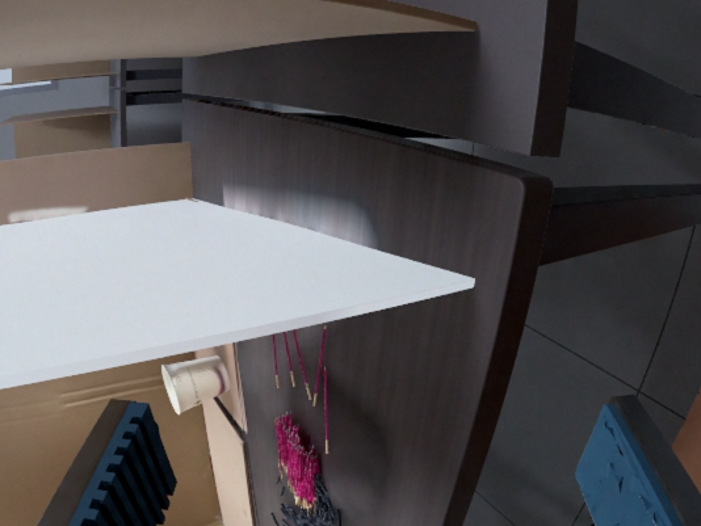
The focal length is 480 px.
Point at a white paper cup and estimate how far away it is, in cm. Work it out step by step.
Pixel: (189, 384)
Edges: (189, 360), (203, 401)
Size in pixels = sqrt((203 - 189)**2 + (401 - 360)**2) = 43 px
Physical size ~ 6.1 cm
Depth = focal length * physical size / size in pixels = 480 * 6.1 / 43 = 68.1 cm
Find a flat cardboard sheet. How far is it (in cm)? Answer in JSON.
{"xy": [226, 455], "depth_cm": 75.4}
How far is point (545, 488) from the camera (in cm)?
111.1
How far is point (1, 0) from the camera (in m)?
0.107
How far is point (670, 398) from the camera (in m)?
0.801
